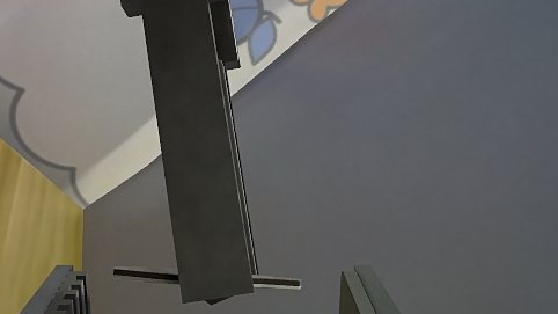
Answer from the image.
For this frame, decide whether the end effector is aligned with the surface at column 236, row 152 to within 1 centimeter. nope
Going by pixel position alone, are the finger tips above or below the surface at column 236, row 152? below
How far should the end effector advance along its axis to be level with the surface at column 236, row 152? 2.0 centimeters
